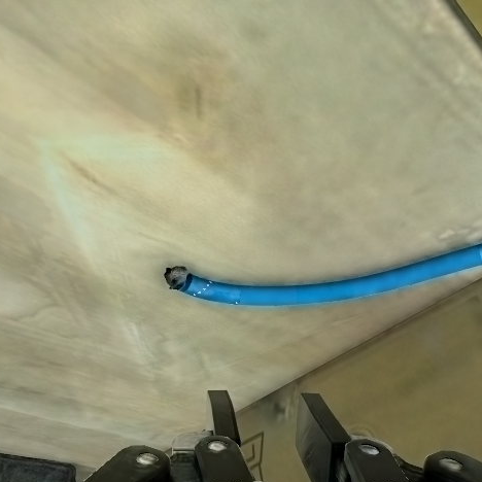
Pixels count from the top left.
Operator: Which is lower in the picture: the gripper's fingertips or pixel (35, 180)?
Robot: the gripper's fingertips
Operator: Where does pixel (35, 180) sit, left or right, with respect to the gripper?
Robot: left
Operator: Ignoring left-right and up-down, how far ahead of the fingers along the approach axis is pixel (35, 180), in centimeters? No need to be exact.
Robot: 8
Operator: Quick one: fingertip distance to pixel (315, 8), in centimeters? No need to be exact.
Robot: 15
